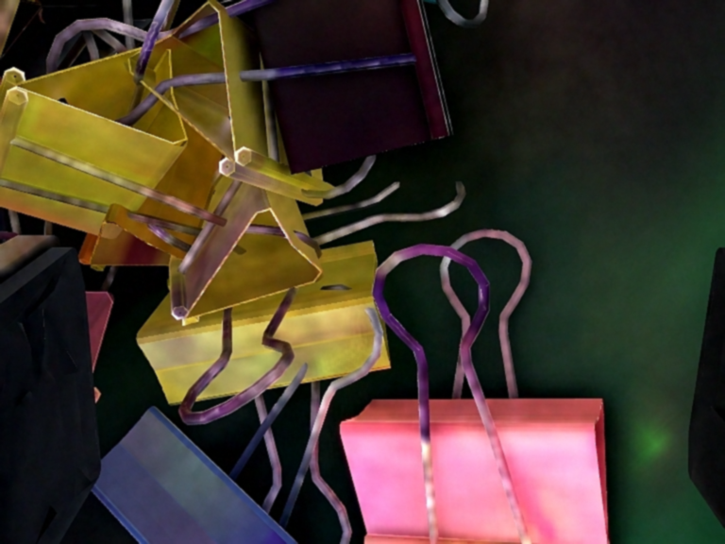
How far from the camera would you say the blue clip at pixel <163, 506> is? Round it. Around 14 cm
How far is the dark binder clip at pixel <338, 76> from me, looking through this camera? Round it. Around 13 cm
how far away is the blue clip at pixel <163, 506> from the pink clip at pixel <435, 472>
Round it. Around 5 cm
Distance, the surface at <282, 324> to the dark binder clip at pixel <338, 76>? Round it. Around 4 cm
Give me the depth of the pink clip at pixel <435, 472>. Round it. Around 14 cm
Work out whether the surface at <247, 390> or the surface at <692, 336> is the more distant one. The surface at <692, 336>
